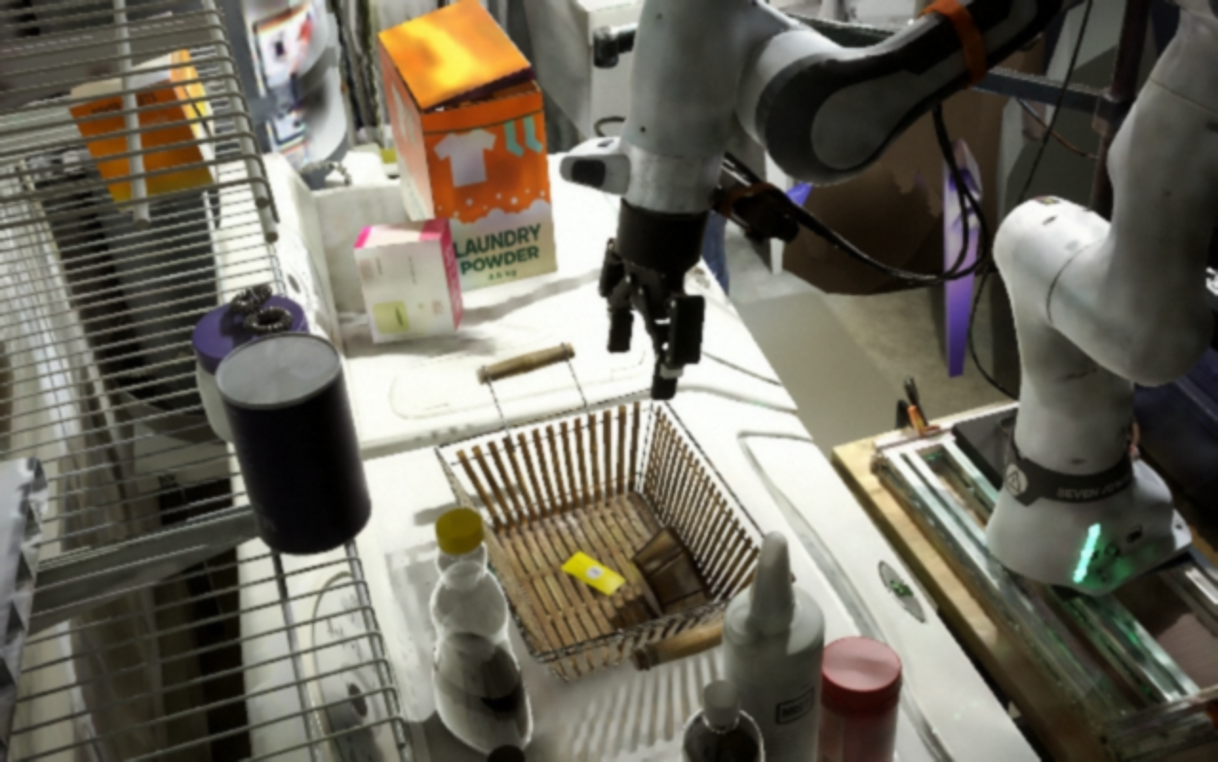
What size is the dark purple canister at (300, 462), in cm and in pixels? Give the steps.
True size ≈ 15.9 cm
Edge pixels: (269, 335), (323, 552)
Apparent size = √((323 − 269)² + (552 − 335)²) = 224 px
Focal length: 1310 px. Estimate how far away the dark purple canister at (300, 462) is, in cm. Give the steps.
Distance = focal length × true size ÷ apparent size = 1310 × 15.9 ÷ 224 = 93.0 cm
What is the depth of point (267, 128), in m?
2.124
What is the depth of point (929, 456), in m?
1.676
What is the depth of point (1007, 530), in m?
1.430
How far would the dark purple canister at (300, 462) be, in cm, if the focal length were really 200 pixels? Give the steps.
Distance = focal length × true size ÷ apparent size = 200 × 15.9 ÷ 224 = 14.2 cm
